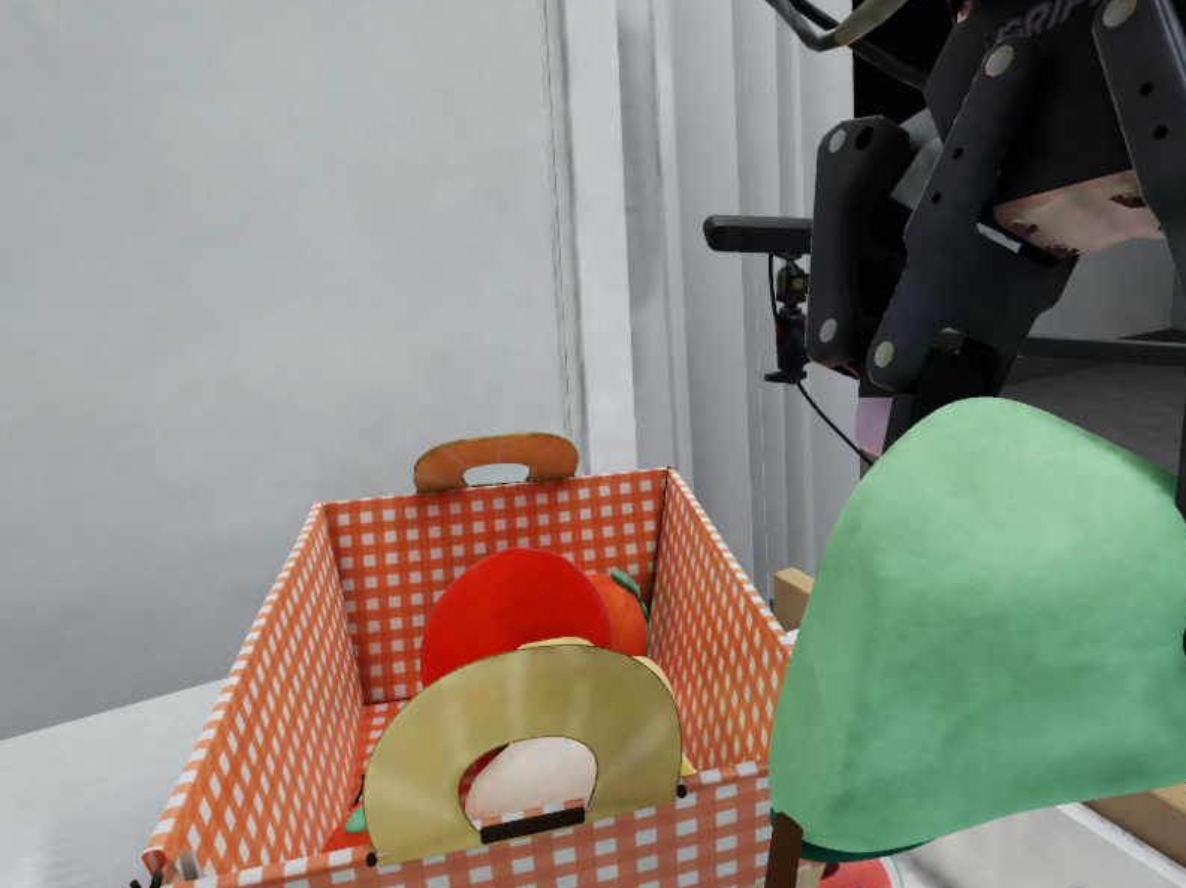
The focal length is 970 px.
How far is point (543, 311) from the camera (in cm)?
65.2
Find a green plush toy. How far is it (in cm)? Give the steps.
Position in the image: (913, 667)
Edges: (923, 418), (1045, 807)
Span in the image = sqrt((1045 - 923)^2 + (807 - 418)^2) = 408 px
Physical span: about 5.6 cm
Depth = focal length * physical span / span in the image = 970 * 5.6 / 408 = 13.3 cm
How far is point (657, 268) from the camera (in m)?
2.065
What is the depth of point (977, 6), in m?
0.200
